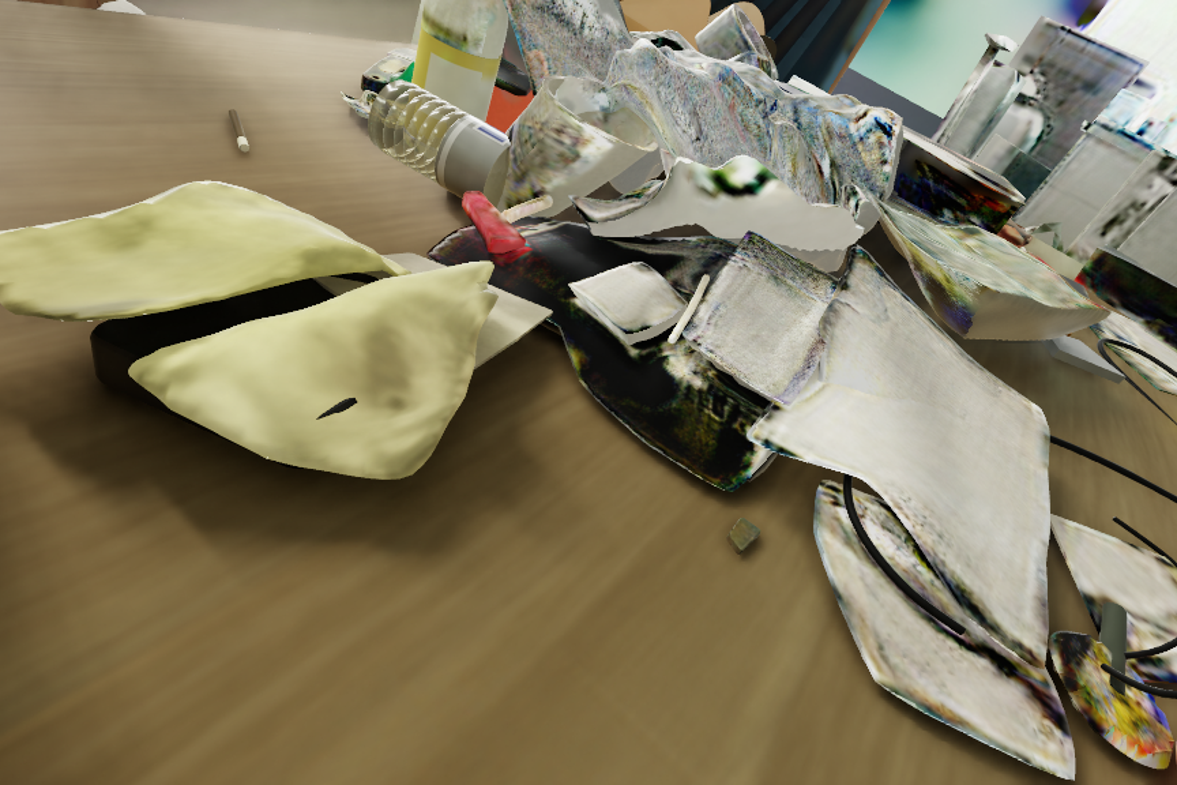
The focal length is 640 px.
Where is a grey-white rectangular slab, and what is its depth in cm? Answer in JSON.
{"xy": [752, 330], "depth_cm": 43.3}
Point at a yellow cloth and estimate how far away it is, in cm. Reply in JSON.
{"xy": [388, 340], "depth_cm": 28.9}
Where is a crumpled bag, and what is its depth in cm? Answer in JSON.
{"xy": [766, 201], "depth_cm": 49.7}
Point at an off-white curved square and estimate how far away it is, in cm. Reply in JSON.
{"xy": [613, 296], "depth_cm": 41.9}
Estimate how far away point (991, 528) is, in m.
0.39
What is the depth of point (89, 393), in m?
0.26
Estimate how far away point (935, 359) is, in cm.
50.5
